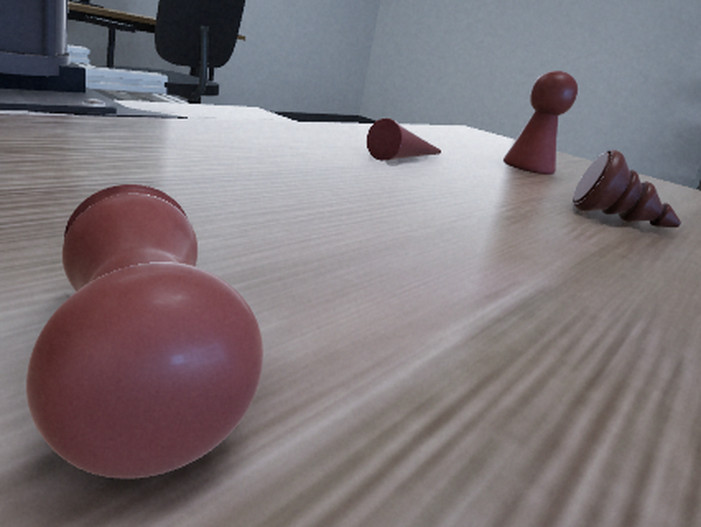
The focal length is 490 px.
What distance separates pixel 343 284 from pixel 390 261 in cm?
2.5

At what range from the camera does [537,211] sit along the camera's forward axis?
0.241m

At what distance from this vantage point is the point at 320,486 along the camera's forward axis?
73 millimetres

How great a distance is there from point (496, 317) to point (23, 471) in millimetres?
103

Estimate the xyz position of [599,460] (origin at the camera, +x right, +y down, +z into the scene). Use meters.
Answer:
(0.044, 0.033, 0.088)

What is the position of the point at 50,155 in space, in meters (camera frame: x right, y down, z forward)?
(-0.112, -0.042, 0.183)

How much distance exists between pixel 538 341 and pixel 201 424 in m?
0.088

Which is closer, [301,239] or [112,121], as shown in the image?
[301,239]

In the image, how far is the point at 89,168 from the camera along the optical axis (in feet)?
0.582

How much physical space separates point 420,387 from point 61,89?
32.7 centimetres

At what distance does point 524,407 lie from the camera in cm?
9.7

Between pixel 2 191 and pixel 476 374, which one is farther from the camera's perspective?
pixel 2 191

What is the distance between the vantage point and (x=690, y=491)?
8.5 cm

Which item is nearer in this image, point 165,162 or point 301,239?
point 301,239

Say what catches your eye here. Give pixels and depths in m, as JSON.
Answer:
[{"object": "red cone", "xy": [399, 140], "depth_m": 0.275}, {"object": "red knobbed rod", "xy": [176, 387], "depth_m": 0.058}, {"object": "dark red toy", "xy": [631, 201], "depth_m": 0.243}]

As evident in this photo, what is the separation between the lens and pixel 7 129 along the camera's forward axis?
0.204 meters

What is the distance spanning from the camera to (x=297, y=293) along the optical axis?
0.399 feet

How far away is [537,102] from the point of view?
0.331 metres
